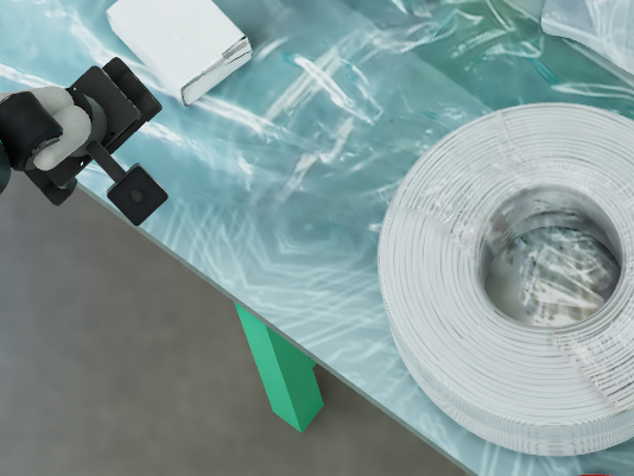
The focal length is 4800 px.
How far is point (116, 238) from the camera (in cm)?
540.3
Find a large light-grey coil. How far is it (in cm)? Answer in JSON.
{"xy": [588, 388], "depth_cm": 439.9}
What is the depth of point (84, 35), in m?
4.70
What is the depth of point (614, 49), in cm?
460.1
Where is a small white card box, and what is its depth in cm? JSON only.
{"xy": [179, 59], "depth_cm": 461.4}
